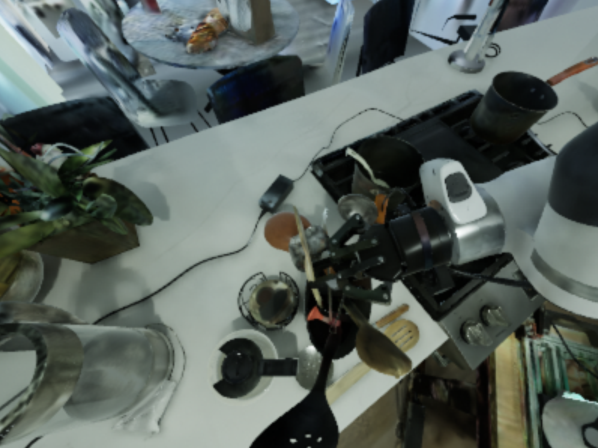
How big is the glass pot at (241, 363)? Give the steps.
Physical size ~ 12.3 cm
Opposite edges: (229, 334), (265, 392)
Size in pixels = sqrt((265 - 229)**2 + (392 - 334)**2) = 68 px
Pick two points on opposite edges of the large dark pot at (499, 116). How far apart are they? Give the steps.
Physical size ~ 16.8 cm
Opposite edges: (515, 70), (549, 111)
Size in pixels = sqrt((549 - 515)**2 + (111 - 70)**2) = 53 px
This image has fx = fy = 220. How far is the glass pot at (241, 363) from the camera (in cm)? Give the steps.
Distance = focal length * physical size / size in pixels = 220 * 12.3 / 68 = 39.8 cm
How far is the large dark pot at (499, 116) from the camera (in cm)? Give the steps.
Distance = focal length * physical size / size in pixels = 220 * 16.8 / 53 = 69.7 cm
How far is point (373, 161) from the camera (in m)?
0.634
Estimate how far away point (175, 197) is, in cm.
63.7
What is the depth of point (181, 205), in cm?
62.8
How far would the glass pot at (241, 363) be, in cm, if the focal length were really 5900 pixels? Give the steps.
Distance = focal length * physical size / size in pixels = 5900 * 12.3 / 68 = 1067.2 cm
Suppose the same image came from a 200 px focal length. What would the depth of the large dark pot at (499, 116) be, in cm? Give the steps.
Distance = focal length * physical size / size in pixels = 200 * 16.8 / 53 = 63.4 cm
